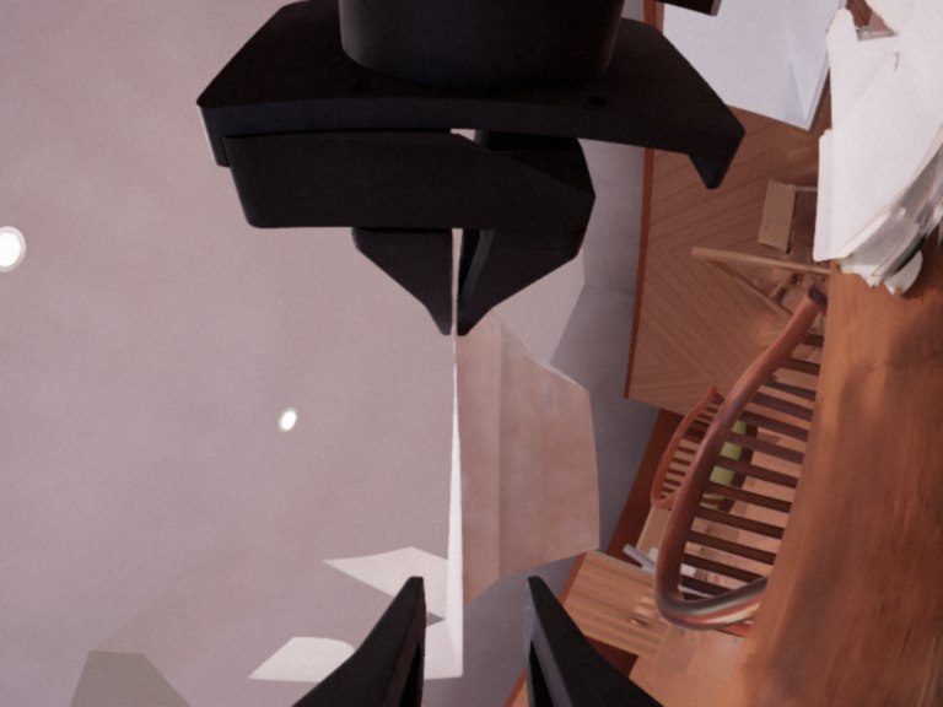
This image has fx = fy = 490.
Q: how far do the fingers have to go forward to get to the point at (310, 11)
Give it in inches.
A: 1.6 inches.
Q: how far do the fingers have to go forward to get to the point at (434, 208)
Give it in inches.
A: 0.6 inches.
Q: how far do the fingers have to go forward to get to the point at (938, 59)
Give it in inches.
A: 4.5 inches.
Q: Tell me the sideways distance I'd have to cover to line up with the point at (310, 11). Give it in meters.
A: Left by 0.041 meters.
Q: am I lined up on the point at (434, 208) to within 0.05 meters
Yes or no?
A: No.
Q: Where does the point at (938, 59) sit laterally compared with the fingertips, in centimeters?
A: Right by 25.9 centimeters.
